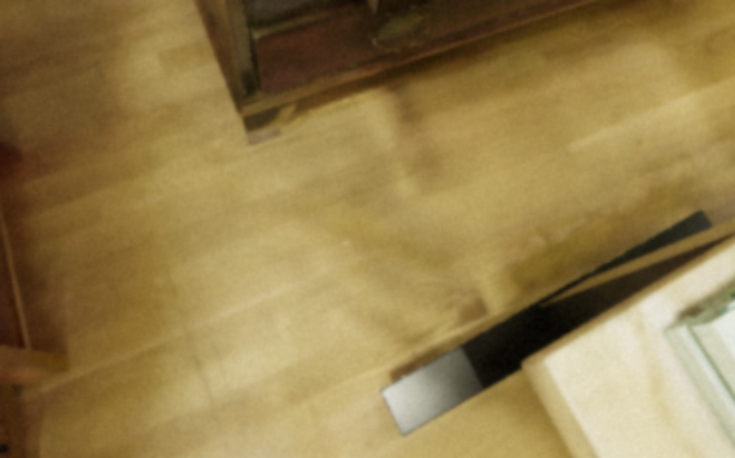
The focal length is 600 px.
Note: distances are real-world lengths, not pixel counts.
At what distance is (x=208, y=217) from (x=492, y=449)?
61.2cm

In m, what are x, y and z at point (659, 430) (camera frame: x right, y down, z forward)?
(0.123, 0.083, 0.258)

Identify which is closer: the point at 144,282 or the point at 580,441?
the point at 580,441

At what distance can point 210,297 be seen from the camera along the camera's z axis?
1.03 meters

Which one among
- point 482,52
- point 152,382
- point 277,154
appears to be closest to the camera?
point 152,382

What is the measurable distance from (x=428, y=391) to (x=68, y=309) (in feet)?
1.93

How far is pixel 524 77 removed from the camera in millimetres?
1197

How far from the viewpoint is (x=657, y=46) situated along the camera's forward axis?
4.094 ft

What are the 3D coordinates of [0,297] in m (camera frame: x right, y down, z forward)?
(-0.503, 0.091, 0.864)

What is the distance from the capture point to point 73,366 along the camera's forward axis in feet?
3.23

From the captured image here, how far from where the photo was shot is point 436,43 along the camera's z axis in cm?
101.7

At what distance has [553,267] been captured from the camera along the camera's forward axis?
109.9 centimetres

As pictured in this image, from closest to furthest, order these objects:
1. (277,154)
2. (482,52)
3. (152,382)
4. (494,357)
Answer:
1. (494,357)
2. (152,382)
3. (277,154)
4. (482,52)

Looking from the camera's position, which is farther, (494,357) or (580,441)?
(494,357)

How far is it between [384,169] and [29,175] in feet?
2.02

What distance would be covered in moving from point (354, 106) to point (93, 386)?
0.64 meters

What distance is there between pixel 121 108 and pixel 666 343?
3.441ft

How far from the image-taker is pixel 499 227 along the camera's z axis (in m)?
1.11

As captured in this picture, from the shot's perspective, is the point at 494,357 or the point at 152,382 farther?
the point at 152,382

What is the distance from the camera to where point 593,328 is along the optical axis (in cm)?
26.7

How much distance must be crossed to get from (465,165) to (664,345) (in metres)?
0.89

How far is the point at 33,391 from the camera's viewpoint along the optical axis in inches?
38.22

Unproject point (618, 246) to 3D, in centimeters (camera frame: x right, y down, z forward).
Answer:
(47.3, 3.0, 112.2)
